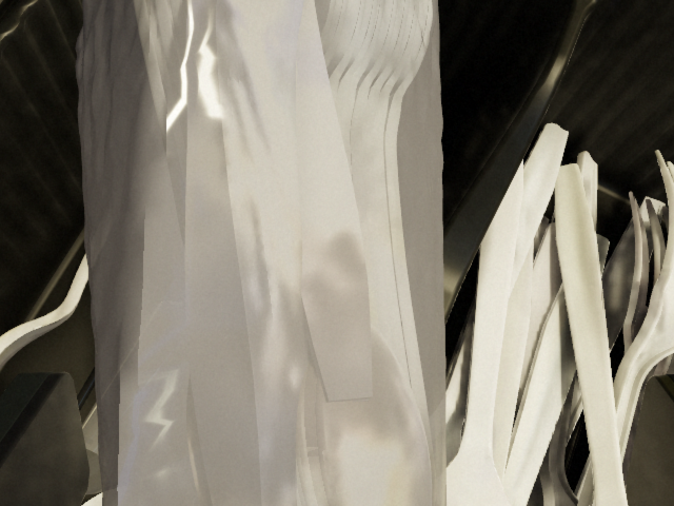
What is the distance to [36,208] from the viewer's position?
0.613ft

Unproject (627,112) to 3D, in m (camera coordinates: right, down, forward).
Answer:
(0.089, -0.043, 0.225)

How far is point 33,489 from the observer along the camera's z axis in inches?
3.60

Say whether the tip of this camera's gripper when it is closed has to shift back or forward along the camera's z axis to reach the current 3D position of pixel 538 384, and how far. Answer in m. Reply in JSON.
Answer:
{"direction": "forward", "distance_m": 0.082}

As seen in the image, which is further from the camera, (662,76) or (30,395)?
(662,76)

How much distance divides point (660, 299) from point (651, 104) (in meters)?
0.065

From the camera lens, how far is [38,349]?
0.659 feet

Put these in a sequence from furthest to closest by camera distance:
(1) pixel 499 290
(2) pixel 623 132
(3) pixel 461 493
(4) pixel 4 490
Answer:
(2) pixel 623 132 > (1) pixel 499 290 > (3) pixel 461 493 > (4) pixel 4 490

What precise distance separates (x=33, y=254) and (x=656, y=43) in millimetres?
177

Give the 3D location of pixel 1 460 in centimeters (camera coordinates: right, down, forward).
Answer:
(-3.8, 2.3, 8.4)

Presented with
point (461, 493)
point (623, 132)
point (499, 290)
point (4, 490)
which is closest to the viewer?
point (4, 490)

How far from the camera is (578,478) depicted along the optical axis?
21.7 centimetres

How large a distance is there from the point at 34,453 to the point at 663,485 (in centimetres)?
8.1

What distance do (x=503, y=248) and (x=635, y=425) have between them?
62 millimetres

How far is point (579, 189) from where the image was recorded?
227 millimetres

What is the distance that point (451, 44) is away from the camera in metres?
0.230

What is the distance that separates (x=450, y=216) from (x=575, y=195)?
52 millimetres

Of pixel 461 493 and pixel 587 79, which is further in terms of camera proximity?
pixel 587 79

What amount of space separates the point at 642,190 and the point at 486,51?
0.243 ft

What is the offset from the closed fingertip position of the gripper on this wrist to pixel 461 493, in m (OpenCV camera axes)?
(0.028, 0.037, 0.062)

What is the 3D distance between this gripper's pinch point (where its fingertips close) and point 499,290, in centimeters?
9.6

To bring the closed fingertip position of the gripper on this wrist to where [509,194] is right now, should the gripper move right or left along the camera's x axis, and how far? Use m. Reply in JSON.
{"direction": "right", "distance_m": 0.049}

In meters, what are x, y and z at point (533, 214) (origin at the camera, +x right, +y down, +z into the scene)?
(0.059, -0.012, 0.223)

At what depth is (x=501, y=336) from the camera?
0.196 m

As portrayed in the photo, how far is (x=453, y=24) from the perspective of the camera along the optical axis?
22.3 cm

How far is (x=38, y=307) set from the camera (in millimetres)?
204
